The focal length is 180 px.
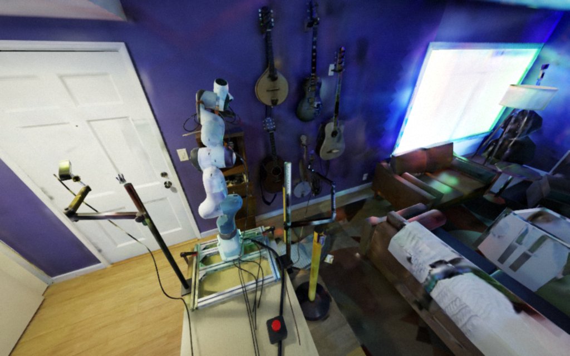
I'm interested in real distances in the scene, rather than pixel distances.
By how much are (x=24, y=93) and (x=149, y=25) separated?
95.5 cm

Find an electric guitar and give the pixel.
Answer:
(309, 85)

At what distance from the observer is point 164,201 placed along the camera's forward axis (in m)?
2.021

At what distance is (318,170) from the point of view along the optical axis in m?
2.669

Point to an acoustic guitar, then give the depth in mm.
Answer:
(274, 173), 2315 mm

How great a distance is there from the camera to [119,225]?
196.5cm

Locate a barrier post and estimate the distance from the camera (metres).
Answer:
[317,303], 1.736 metres

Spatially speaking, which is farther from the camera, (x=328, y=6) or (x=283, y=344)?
(x=328, y=6)

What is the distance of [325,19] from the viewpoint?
5.628 ft

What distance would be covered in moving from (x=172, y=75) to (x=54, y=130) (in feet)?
3.160

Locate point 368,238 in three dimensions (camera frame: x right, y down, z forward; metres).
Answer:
(0.840, 0.611, 1.853)

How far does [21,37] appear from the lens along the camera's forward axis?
1.129 meters

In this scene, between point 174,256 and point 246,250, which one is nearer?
point 246,250

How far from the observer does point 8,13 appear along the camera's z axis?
99.1 centimetres

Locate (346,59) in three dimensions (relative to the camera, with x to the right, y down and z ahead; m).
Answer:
(0.662, -1.278, 1.988)

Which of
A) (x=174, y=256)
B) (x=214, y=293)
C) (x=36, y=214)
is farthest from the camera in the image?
(x=174, y=256)

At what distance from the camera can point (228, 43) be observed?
1.529 meters

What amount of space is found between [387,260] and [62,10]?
275.9cm

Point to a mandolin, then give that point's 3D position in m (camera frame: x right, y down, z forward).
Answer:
(274, 90), at (-0.098, -0.837, 1.765)

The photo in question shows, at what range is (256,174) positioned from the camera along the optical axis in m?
2.293

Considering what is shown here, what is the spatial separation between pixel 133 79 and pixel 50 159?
94.1 centimetres

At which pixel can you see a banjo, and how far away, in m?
(302, 191), 2.594 m
